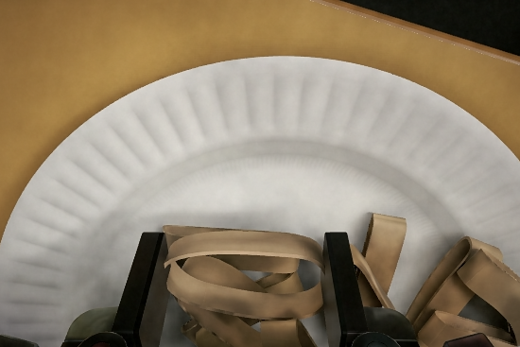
My fingers vs the rubber band near <380, 260>: how far apart, left to right? -> Right 50 millimetres
Distance the end effector must still advance to come level with the rubber band near <380, 260>? -> 18 millimetres
